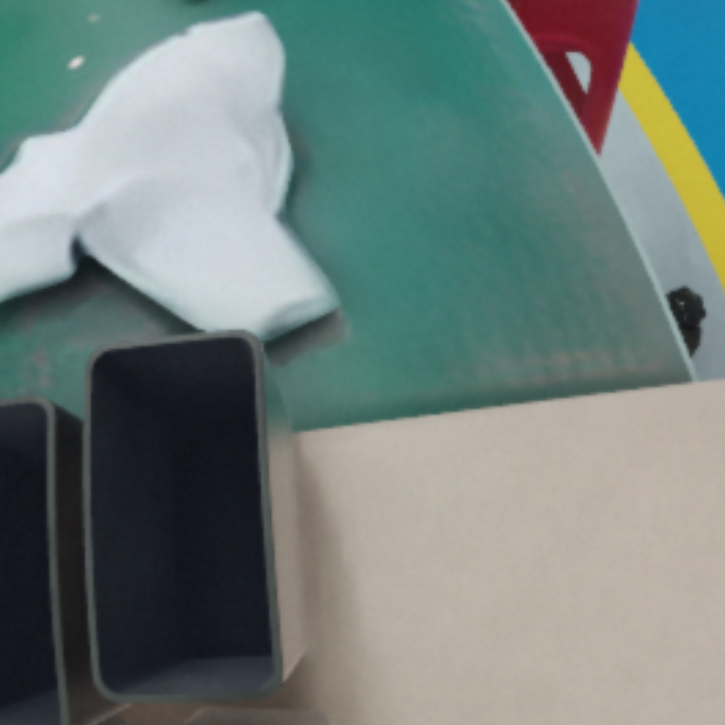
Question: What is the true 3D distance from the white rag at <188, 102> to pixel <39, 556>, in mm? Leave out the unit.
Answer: 112

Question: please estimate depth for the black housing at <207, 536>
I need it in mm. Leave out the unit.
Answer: 134

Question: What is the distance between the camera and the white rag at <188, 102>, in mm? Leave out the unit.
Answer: 149

